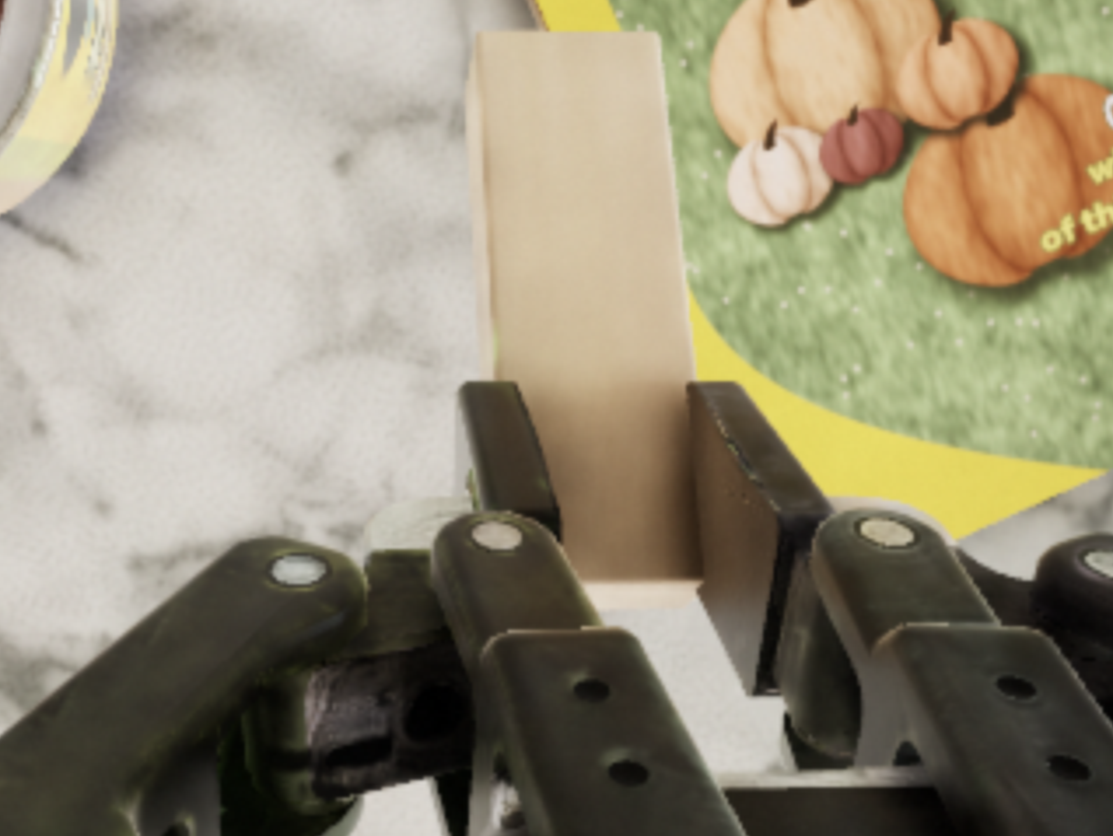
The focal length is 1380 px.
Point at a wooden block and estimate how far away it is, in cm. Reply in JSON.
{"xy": [540, 320], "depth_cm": 17.0}
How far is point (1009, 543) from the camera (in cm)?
28.3
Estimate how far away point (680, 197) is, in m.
0.259
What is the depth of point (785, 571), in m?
0.137
